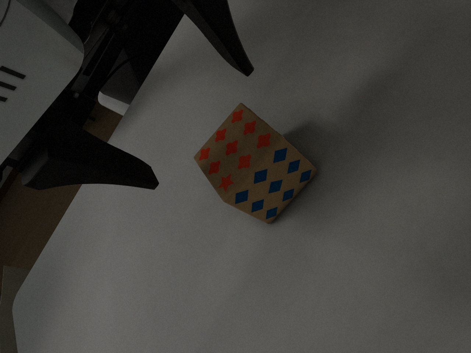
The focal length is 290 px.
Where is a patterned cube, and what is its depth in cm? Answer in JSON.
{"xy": [245, 147], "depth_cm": 19.4}
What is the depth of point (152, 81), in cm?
46.6
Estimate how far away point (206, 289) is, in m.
0.240
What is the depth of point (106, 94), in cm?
105.0
